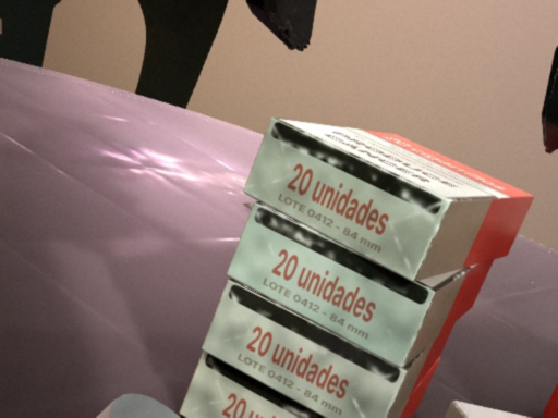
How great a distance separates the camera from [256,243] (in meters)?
0.234

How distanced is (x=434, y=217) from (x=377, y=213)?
0.015 m

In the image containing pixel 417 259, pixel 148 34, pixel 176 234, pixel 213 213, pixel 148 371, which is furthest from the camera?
pixel 148 34

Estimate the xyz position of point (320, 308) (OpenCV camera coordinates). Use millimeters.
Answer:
(11, 26, 227)

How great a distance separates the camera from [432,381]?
35.5 centimetres

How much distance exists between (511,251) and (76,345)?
19.73 inches

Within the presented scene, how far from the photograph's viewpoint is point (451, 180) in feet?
0.808

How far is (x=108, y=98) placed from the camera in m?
0.681

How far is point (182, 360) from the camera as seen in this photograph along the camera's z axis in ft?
0.940

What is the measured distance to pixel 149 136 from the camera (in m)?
0.603

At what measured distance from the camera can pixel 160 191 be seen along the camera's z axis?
1.567ft

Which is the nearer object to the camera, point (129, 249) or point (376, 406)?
point (376, 406)

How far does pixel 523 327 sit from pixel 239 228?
173 millimetres

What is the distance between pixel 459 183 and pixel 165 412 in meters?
0.116

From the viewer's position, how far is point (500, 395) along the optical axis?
36.9 centimetres

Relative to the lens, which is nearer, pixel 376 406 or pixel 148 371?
pixel 376 406

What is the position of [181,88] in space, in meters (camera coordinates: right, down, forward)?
(-0.110, -0.136, 0.975)
